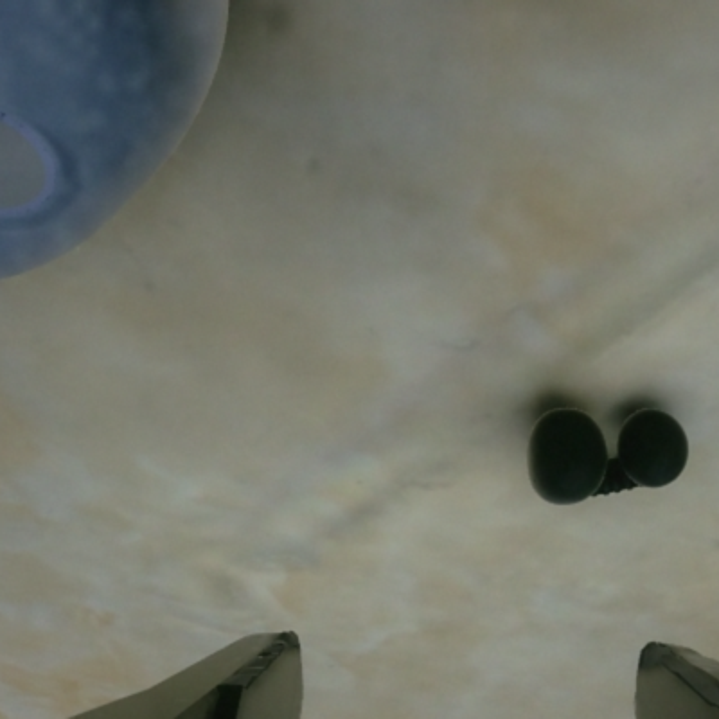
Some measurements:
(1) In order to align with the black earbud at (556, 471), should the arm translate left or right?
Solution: right
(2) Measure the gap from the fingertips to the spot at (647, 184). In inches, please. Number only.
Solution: 2.6
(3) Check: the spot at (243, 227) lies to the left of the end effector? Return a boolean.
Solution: True
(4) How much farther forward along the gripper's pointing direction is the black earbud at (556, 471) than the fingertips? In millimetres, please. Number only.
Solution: 37
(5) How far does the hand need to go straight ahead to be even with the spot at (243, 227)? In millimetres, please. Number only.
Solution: 45
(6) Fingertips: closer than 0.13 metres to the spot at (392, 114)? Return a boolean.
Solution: True
